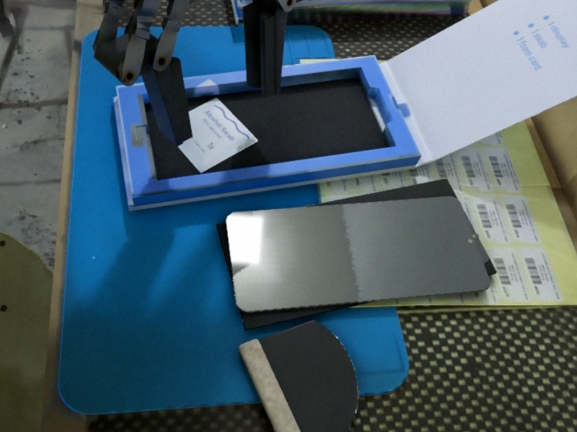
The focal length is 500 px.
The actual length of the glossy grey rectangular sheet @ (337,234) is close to 0.169 meters.
